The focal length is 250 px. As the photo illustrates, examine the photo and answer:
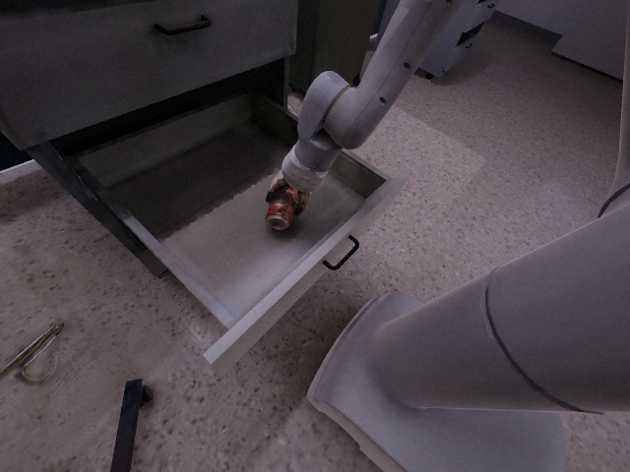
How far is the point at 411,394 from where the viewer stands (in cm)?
43.6

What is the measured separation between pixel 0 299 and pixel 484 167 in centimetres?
226.9

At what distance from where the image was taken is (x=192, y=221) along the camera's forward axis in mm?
609

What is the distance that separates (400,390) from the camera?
1.529ft

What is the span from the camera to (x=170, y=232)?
586 mm

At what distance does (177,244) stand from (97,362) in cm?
52.1

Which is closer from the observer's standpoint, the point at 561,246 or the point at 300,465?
the point at 561,246

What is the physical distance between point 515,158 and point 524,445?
1.678 m

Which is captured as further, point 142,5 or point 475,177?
point 475,177

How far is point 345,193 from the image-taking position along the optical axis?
28.68 inches

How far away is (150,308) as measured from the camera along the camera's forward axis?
2.757 feet

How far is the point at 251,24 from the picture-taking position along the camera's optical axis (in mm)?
513

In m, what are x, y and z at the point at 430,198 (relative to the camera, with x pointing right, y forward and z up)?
(0.614, 1.308, 0.201)

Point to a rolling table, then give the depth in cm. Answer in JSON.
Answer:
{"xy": [140, 395], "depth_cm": 64.8}

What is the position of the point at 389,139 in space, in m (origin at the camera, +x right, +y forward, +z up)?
(0.464, 1.539, 0.606)

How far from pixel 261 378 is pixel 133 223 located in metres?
0.588

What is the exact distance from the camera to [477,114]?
6.084ft

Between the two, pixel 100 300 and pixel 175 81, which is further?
pixel 100 300
